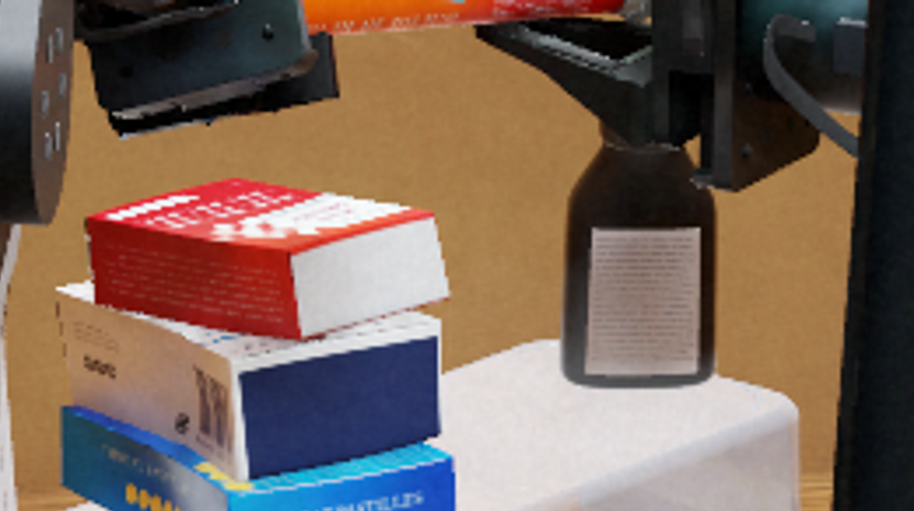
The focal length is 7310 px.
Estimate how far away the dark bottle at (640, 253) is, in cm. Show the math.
Physical size ≈ 5.1 cm
Edge pixels: (564, 253), (717, 253)
Apparent size = 717 − 564 = 153 px
Distance from the camera = focal length × physical size / apparent size = 7310 × 5.1 / 153 = 243.7 cm
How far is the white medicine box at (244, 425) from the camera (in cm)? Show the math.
Physical size ≈ 4.5 cm
Edge pixels: (240, 482), (252, 336)
Apparent size = √((252 − 240)² + (482 − 336)²) = 146 px
Distance from the camera = focal length × physical size / apparent size = 7310 × 4.5 / 146 = 225.3 cm
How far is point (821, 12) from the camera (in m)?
2.179
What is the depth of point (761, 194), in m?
2.650
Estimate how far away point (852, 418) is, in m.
1.846
